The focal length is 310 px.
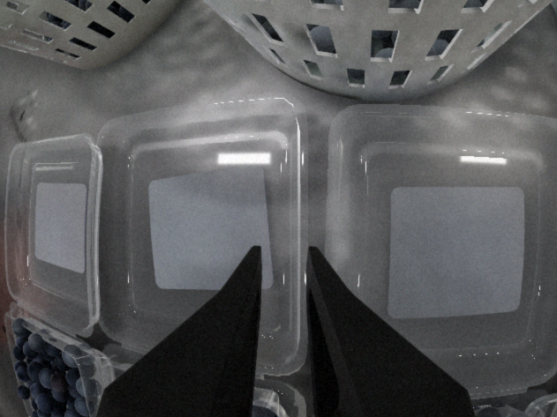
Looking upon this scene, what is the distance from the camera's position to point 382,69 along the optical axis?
86mm

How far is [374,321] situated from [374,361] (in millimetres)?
13

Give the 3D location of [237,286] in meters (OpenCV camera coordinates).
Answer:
(-0.011, 0.020, 0.078)

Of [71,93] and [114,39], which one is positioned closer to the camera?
[114,39]

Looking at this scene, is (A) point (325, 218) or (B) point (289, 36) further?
(A) point (325, 218)

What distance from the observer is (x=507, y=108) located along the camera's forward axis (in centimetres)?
11.3

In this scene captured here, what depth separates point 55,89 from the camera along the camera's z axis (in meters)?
0.19

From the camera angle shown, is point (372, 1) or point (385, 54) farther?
point (385, 54)

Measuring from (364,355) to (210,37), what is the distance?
0.550 feet

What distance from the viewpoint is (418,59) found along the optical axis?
0.248 ft

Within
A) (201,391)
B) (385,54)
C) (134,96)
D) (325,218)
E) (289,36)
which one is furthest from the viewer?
(134,96)

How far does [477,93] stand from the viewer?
0.12 meters

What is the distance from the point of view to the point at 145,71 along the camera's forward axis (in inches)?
6.40

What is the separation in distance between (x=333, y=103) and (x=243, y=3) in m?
0.08

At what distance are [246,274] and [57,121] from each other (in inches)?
8.04

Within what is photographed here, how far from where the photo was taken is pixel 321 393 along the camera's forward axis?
0.271ft

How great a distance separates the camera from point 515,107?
111 millimetres

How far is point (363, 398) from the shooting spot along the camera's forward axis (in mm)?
41

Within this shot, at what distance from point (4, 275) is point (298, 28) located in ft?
1.05

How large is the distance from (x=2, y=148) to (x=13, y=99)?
4.9 cm

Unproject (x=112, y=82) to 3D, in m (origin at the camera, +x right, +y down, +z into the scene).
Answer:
(-0.109, -0.081, 0.170)

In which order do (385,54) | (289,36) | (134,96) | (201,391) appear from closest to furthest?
1. (201,391)
2. (289,36)
3. (385,54)
4. (134,96)

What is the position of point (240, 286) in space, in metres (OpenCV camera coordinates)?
(-0.010, 0.020, 0.078)
